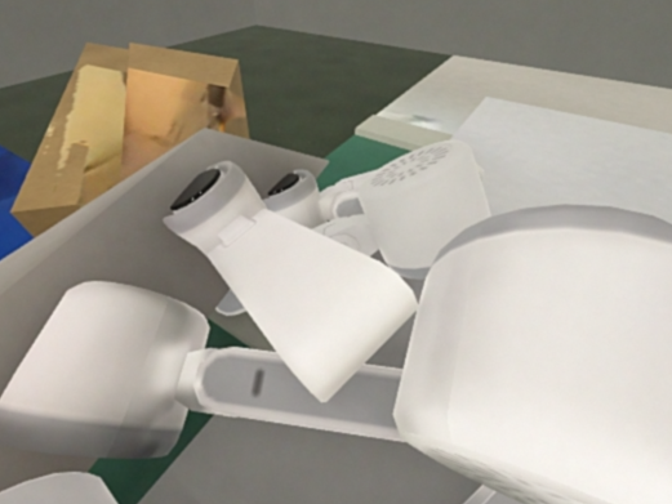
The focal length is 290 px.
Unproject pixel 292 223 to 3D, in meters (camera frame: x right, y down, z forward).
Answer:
(-0.019, -0.011, 0.118)

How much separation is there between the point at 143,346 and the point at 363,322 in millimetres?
75

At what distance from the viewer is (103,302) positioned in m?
0.090

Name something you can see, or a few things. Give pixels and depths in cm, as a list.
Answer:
- white gadget (81, 369): 7.8 cm

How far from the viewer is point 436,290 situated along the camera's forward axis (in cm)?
7.3

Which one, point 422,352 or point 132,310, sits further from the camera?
point 132,310

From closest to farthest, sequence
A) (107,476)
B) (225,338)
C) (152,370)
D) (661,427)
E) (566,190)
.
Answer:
(661,427) < (152,370) < (107,476) < (225,338) < (566,190)

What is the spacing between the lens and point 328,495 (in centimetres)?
10.2

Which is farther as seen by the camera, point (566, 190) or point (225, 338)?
point (566, 190)

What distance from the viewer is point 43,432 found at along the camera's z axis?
69mm

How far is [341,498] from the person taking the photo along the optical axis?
10.2cm

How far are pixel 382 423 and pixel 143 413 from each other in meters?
0.076

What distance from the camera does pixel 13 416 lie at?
7.0 cm

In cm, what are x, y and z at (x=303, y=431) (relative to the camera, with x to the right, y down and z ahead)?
(-1.4, 7.6, 11.6)

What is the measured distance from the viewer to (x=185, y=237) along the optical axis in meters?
0.149

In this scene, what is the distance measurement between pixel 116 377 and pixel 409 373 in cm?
8.7

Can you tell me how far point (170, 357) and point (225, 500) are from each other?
0.186 ft

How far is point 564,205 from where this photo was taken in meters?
0.067
